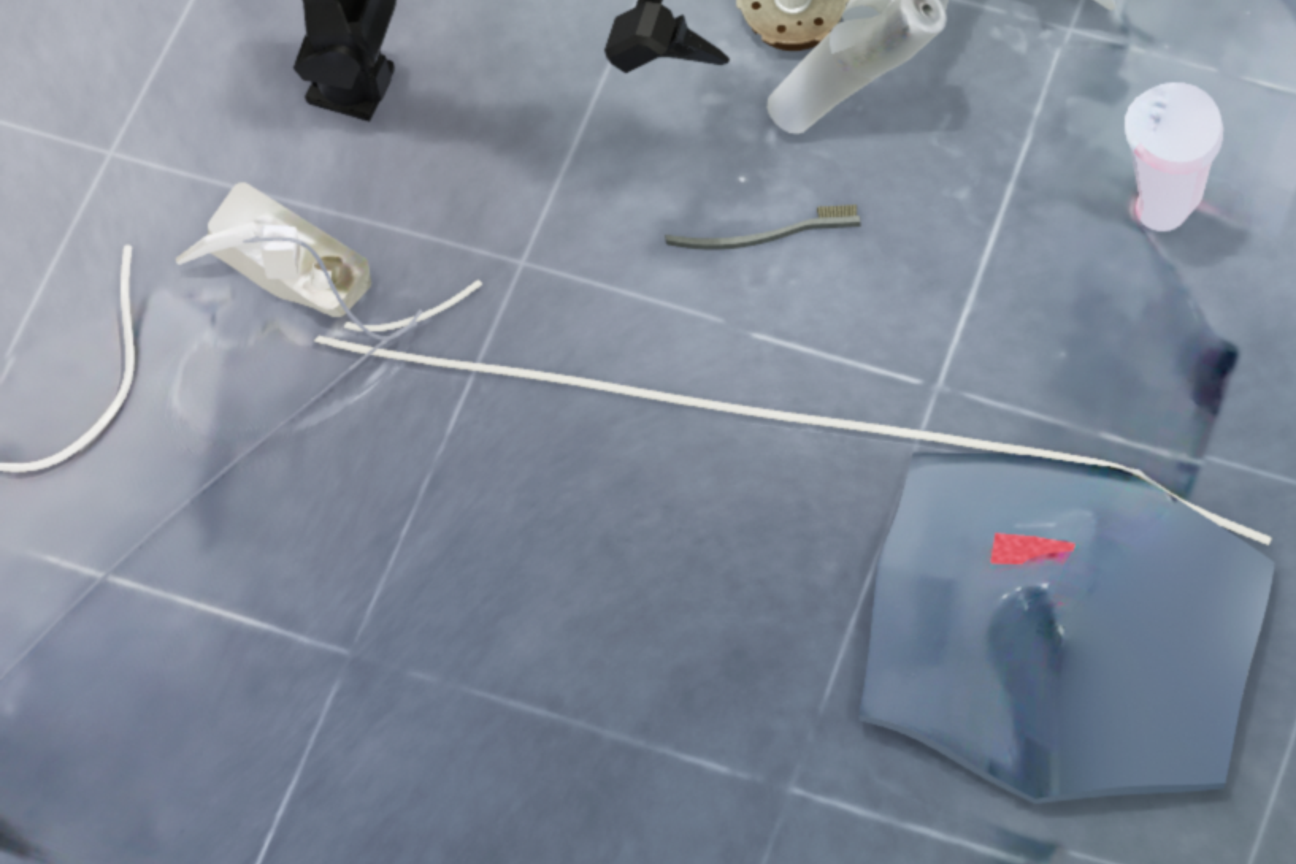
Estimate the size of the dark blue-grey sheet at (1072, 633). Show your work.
Real size ≈ 31.5 cm
Endpoints: (875, 587), (1248, 674)
Apparent size = √((1248 − 875)² + (674 − 587)²) = 383 px
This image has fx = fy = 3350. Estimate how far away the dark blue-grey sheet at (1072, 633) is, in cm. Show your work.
Depth = focal length × real size ÷ apparent size = 3350 × 31.5 ÷ 383 = 275.5 cm
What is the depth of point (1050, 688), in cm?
271.8
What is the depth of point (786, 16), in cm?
307.7
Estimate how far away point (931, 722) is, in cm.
272.7
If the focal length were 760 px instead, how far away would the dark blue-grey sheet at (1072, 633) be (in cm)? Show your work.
Depth = focal length × real size ÷ apparent size = 760 × 31.5 ÷ 383 = 62.5 cm
